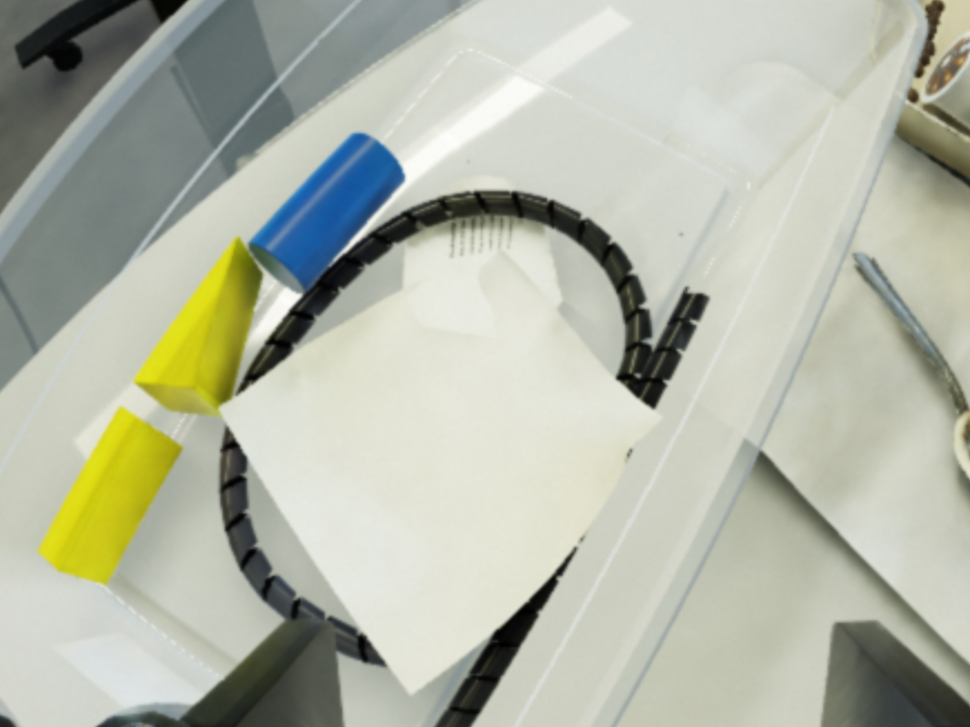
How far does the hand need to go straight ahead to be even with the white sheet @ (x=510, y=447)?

149mm

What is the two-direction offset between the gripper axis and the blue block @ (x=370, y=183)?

left by 75mm and up by 112mm

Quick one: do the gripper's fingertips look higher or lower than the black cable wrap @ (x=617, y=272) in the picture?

lower

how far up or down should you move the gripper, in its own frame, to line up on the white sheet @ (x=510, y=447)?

up by 16mm

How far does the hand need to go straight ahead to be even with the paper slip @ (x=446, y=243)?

182mm

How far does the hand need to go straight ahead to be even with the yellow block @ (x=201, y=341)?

130mm

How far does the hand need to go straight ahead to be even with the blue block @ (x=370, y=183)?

163mm

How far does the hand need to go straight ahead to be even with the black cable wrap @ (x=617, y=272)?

174mm

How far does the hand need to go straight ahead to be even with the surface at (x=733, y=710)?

139mm

